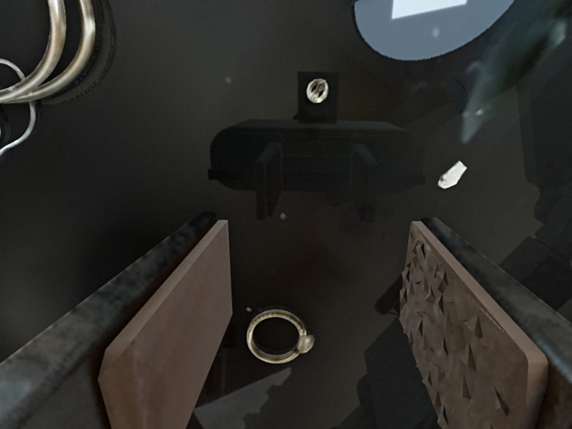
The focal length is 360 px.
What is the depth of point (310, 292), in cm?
13.3
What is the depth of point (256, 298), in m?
0.134
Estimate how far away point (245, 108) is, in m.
0.113
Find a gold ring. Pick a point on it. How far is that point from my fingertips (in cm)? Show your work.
Where the fingertips would meet: at (316, 269), depth ~ 8.6 cm
Gold ring: at (300, 348), depth ~ 13.2 cm
Forward = object depth - fingertip depth = 13.2 - 8.6 = 4.6 cm
Right of the fingertips ~ -0.4 cm
Down from the fingertips ~ 3.4 cm
Distance = sqrt(forward**2 + right**2 + down**2) = sqrt(4.6**2 + (-0.4)**2 + 3.4**2) = 5.7 cm
